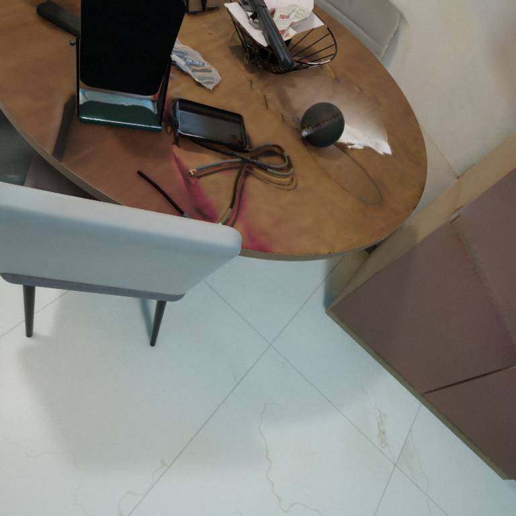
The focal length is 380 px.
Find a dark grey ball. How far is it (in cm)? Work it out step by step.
Pixel: (317, 122)
Opposite edges: (306, 141), (338, 108)
Span in the image = √((338 - 306)² + (141 - 108)²) = 46 px
Physical span ≈ 10.0 cm
Depth = focal length · physical span / span in the image = 380 · 10.0 / 46 = 82.6 cm
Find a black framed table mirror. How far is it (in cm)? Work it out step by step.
Pixel: (135, 37)
Opposite edges: (76, 54), (171, 66)
Span in the image = √((171 - 76)² + (66 - 54)²) = 96 px
Physical span ≈ 15.1 cm
Depth = focal length · physical span / span in the image = 380 · 15.1 / 96 = 59.8 cm
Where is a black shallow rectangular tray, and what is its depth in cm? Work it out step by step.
Pixel: (191, 121)
Opposite edges: (176, 116), (245, 130)
Span in the image = √((245 - 176)² + (130 - 116)²) = 70 px
Physical span ≈ 14.9 cm
Depth = focal length · physical span / span in the image = 380 · 14.9 / 70 = 80.9 cm
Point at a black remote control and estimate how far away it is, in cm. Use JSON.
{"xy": [62, 21], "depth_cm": 78.7}
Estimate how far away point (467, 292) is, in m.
1.18
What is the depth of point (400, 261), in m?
1.26
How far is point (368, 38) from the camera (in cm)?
135.7
